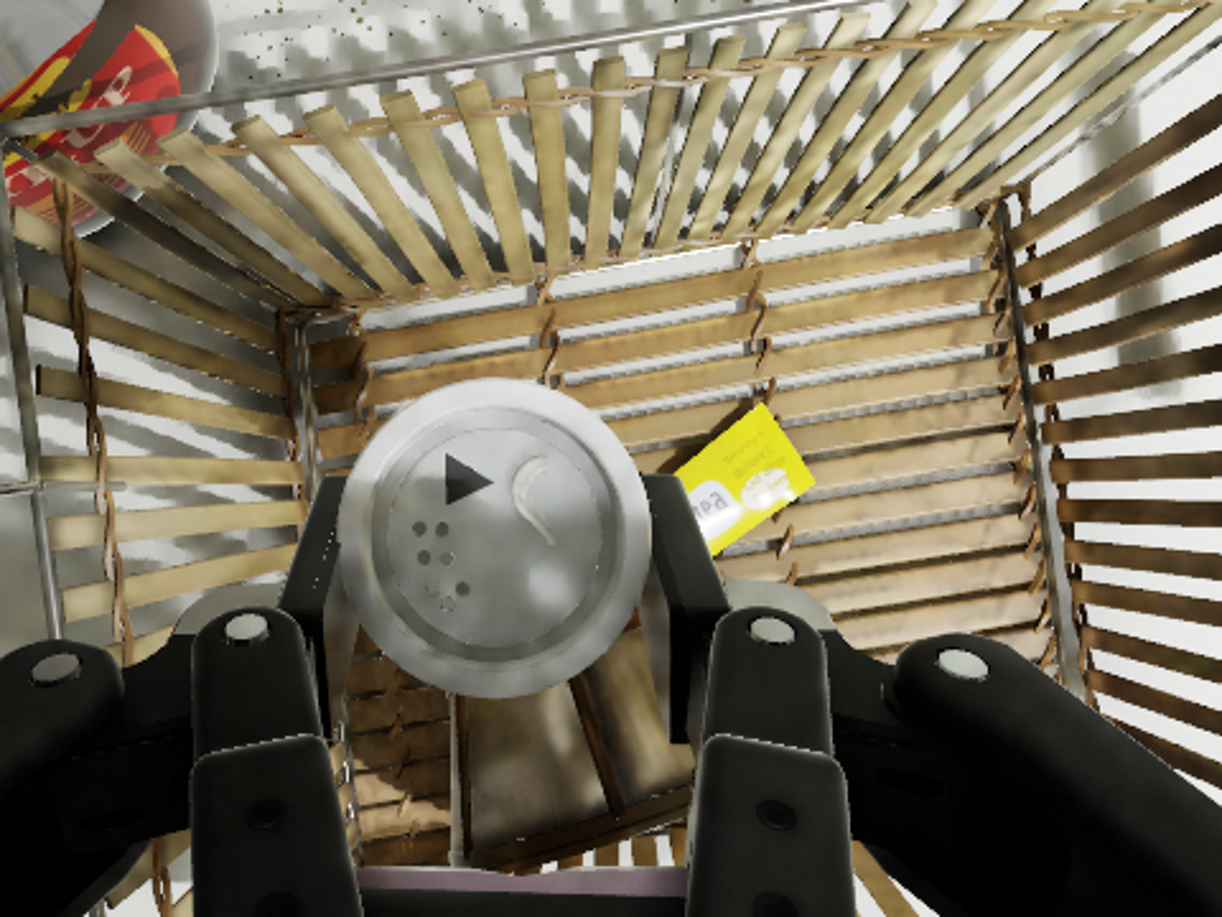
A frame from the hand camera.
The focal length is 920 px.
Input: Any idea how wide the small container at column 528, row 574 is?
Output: Just about 4.1cm.
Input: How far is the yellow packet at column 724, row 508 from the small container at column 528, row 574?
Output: 18.5cm
